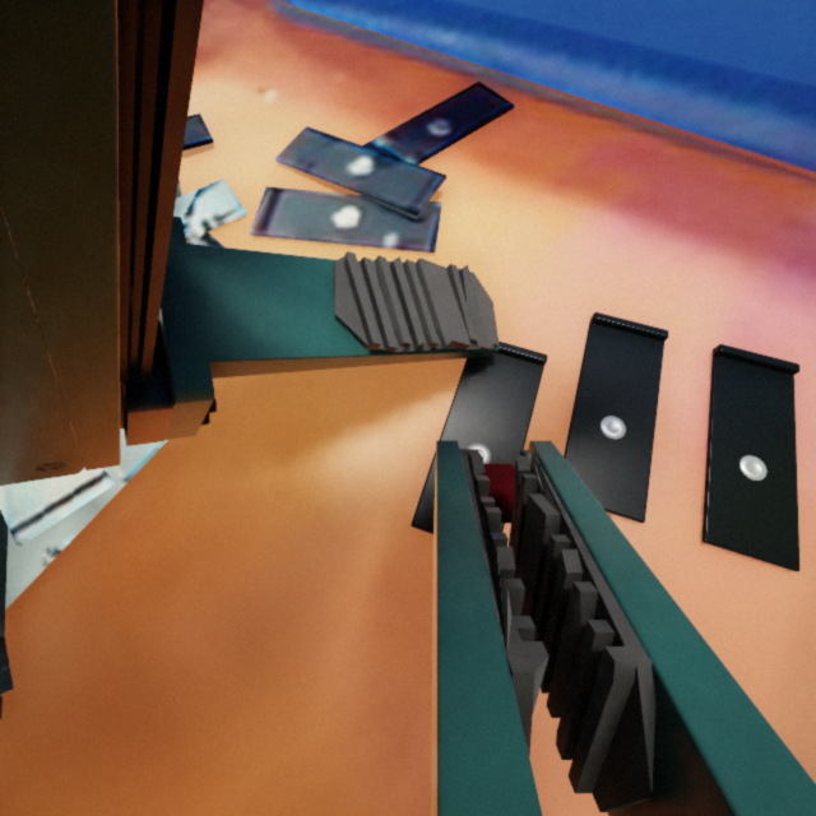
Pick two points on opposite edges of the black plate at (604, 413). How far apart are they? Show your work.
True span ≈ 2.2 cm
Edge pixels: (572, 411), (655, 422)
Apparent span = √((655 − 572)² + (422 − 411)²) = 84 px
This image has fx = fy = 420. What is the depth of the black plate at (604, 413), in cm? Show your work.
Distance from the camera = focal length × true span / apparent span = 420 × 2.2 / 84 = 11.0 cm
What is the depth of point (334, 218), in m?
0.15
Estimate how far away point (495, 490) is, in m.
0.10
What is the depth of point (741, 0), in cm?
17.2
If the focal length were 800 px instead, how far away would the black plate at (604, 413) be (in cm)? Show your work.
Distance from the camera = focal length × true span / apparent span = 800 × 2.2 / 84 = 21.0 cm
